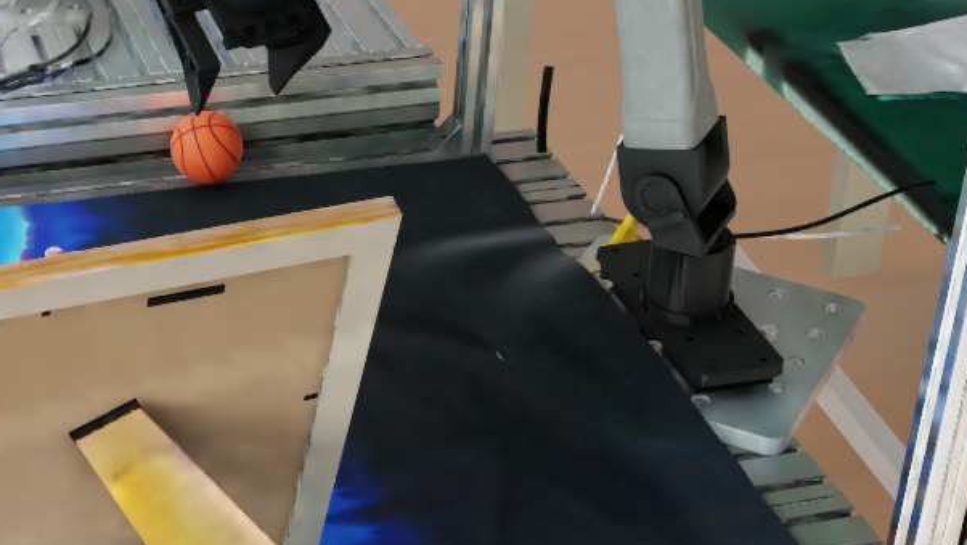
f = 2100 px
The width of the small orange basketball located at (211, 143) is 6 cm.
